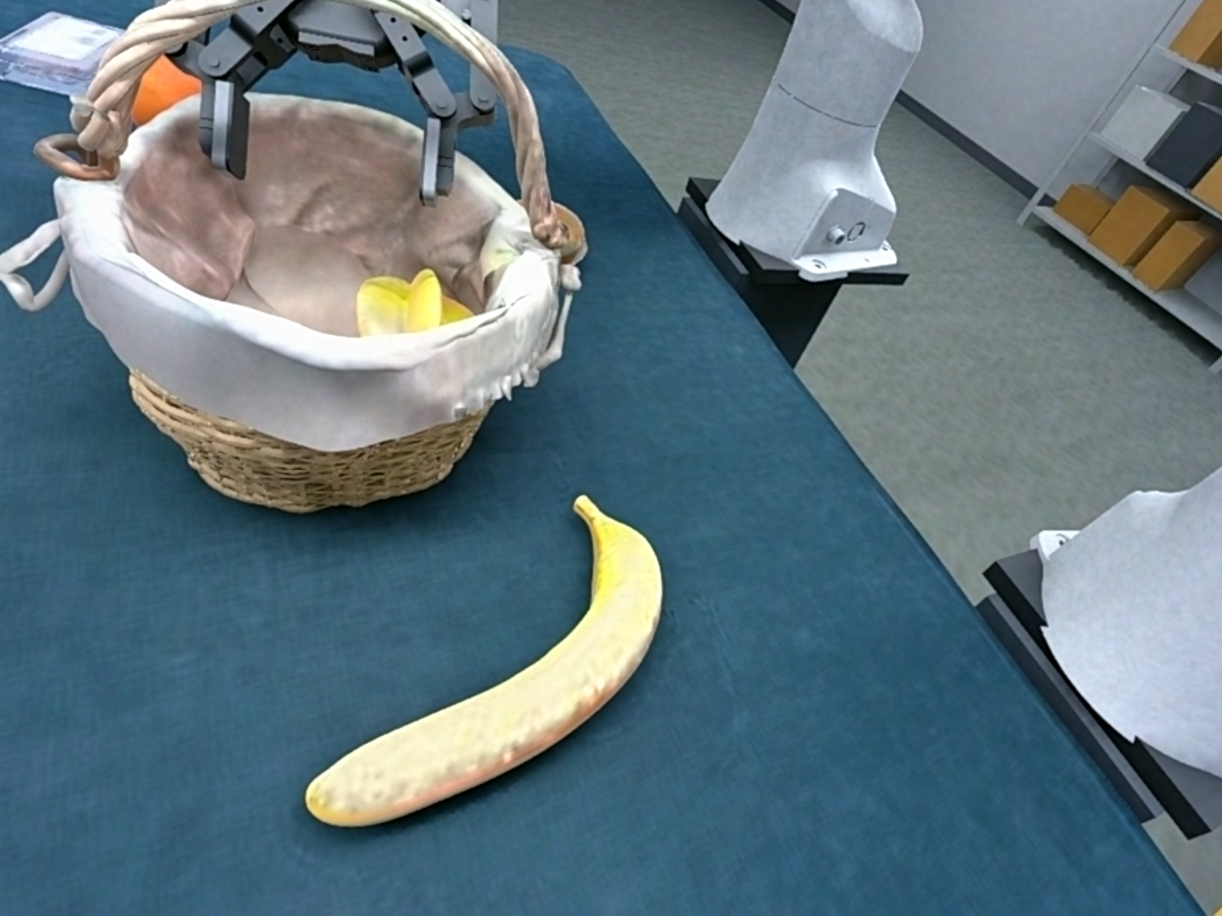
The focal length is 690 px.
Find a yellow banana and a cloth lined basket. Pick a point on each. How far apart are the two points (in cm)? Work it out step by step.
Yellow banana: at (555, 691), depth ≈ 27.5 cm
Cloth lined basket: at (352, 424), depth ≈ 26.8 cm
Gap across the image ≈ 13.3 cm
Depth gap = 27.5 − 26.8 = 0.7 cm
Distance = √(gap across the image² + depth gap²) = √(13.3² + 0.7²) = 13.3 cm
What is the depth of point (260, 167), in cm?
37.8
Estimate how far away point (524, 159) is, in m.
0.329
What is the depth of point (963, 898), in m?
0.310
